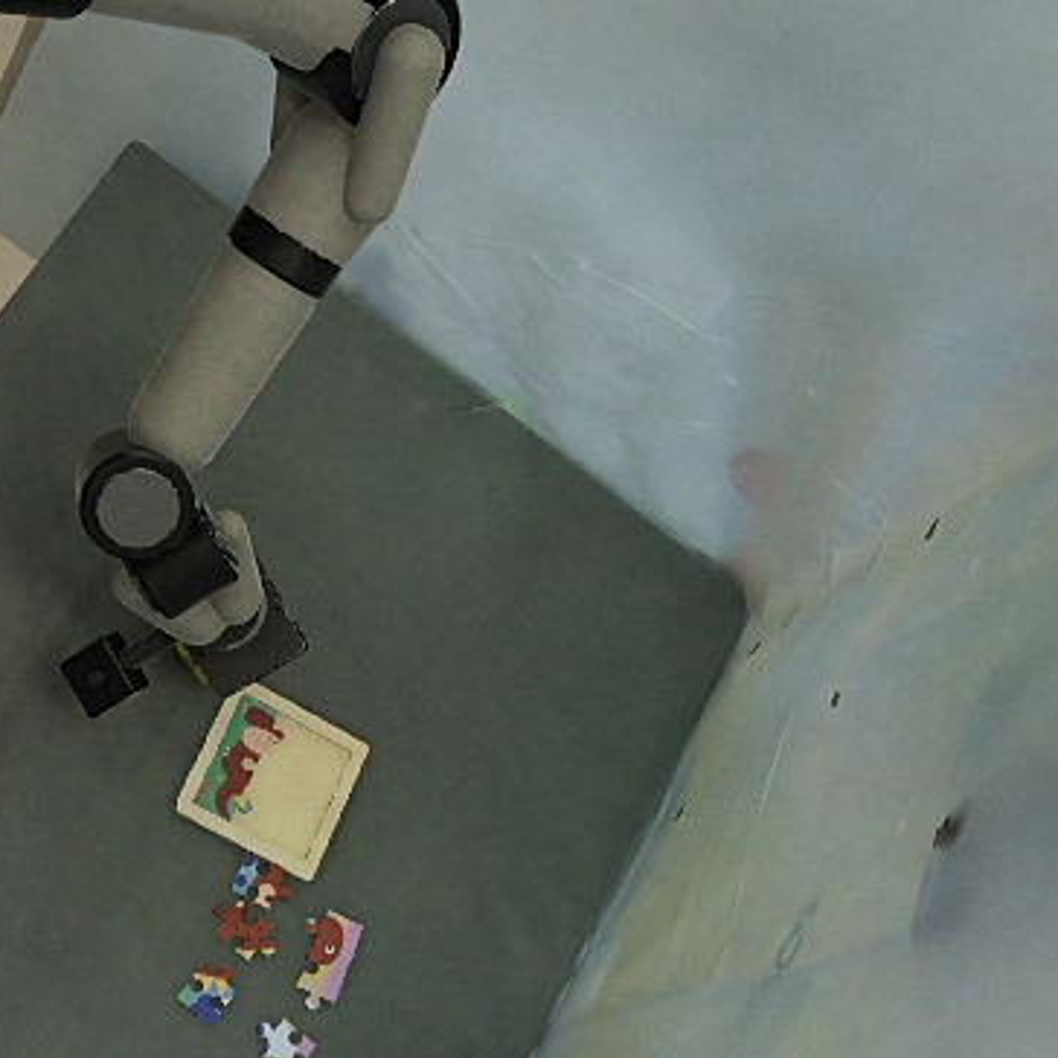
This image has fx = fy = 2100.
Q1. Does the wooden puzzle board at [277, 824] surpass 0.2 meters in width?
A1. no

